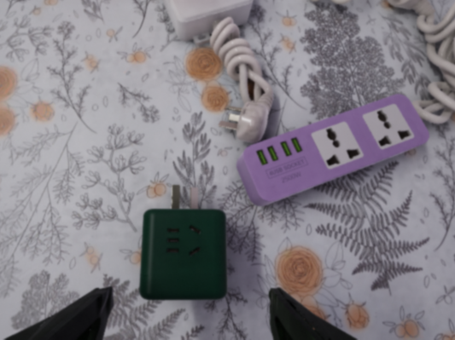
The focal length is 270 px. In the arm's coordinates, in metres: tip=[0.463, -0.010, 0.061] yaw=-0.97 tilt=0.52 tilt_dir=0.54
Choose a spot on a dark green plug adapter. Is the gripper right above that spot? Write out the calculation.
Dark green plug adapter: pixel (196, 252)
Spot straight below the gripper: (187, 289)
Offset right in the image ≈ 0.006 m
Offset up in the image ≈ 0.021 m
Image right, in the arm's axes = (cos(yaw), sin(yaw)) = (cos(-0.97), sin(-0.97)) = (0.565, -0.825)
Image up, in the arm's axes = (-sin(yaw), cos(yaw)) = (0.825, 0.565)
Move = offset right · image right + offset up · image up = 0.006 · (0.565, -0.825) + 0.021 · (0.825, 0.565) = (0.021, 0.007) m
Target = tip + move = (0.463, -0.010) + (0.021, 0.007) = (0.484, -0.003) m
Length of the move = √(0.021² + 0.007²) = 0.022 m
Lined up (within 0.02 m)? 0.022 ≥ 0.02, so no
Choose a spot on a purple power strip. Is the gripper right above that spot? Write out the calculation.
Purple power strip: pixel (390, 132)
Spot straight below the gripper: (187, 289)
Offset right in the image ≈ 0.170 m
Offset up in the image ≈ 0.115 m
Image right, in the arm's axes = (cos(yaw), sin(yaw)) = (cos(-0.97), sin(-0.97)) = (0.565, -0.825)
Image up, in the arm's axes = (-sin(yaw), cos(yaw)) = (0.825, 0.565)
Move = offset right · image right + offset up · image up = 0.170 · (0.565, -0.825) + 0.115 · (0.825, 0.565) = (0.191, -0.075) m
Target = tip + move = (0.463, -0.010) + (0.191, -0.075) = (0.654, -0.085) m
Length of the move = √(0.191² + (-0.075)²) = 0.205 m
Lined up (within 0.02 m)? 0.205 ≥ 0.02, so no
